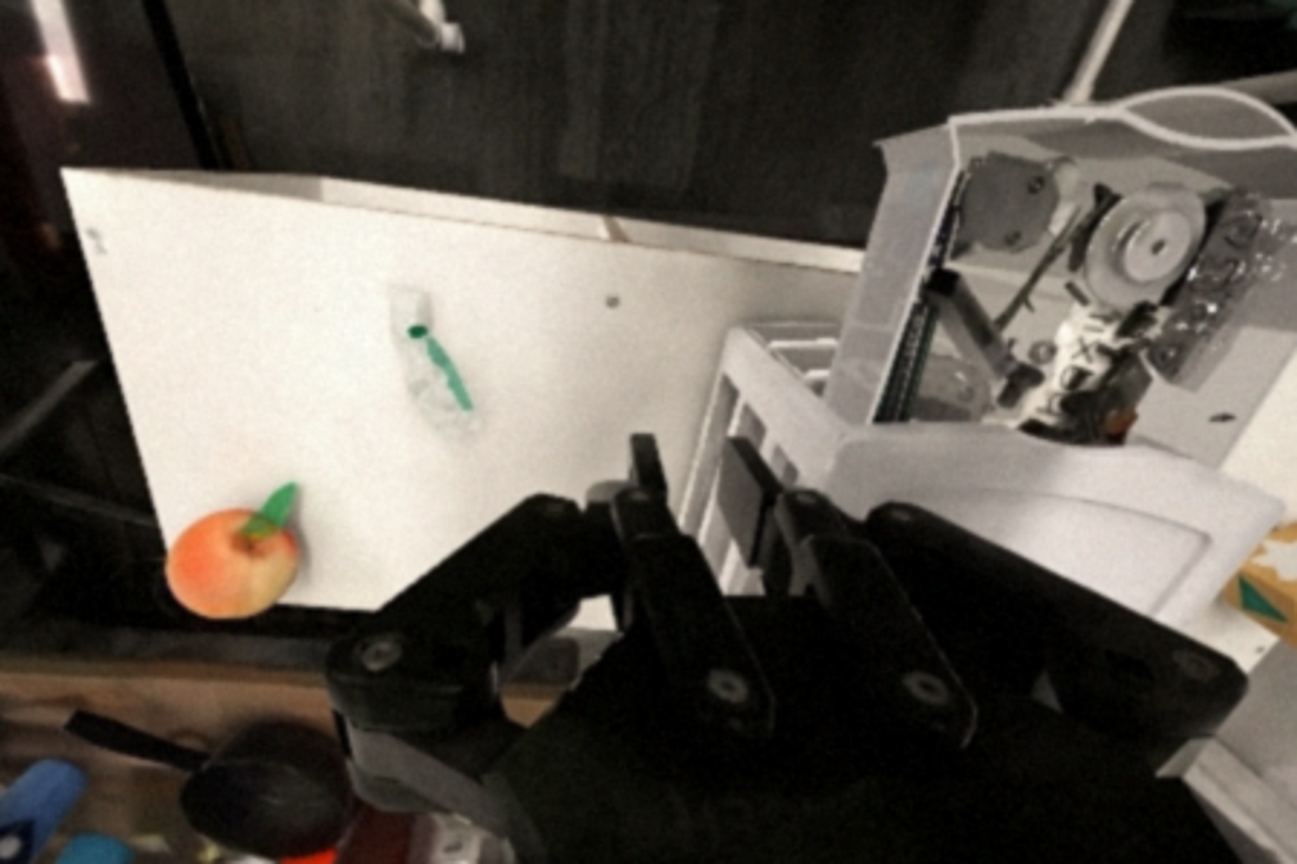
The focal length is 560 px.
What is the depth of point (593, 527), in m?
0.12
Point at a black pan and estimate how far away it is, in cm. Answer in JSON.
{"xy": [255, 793], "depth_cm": 66.6}
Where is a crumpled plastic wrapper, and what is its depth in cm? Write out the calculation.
Location: (434, 377)
Opposite edges: (390, 283), (459, 434)
Apparent size = sqrt((459 - 390)^2 + (434 - 283)^2) = 166 px
Real size: about 10.0 cm
Distance from the camera = focal length * real size / apparent size = 560 * 10.0 / 166 = 33.7 cm
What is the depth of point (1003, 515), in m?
0.21
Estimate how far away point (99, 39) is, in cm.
55.6
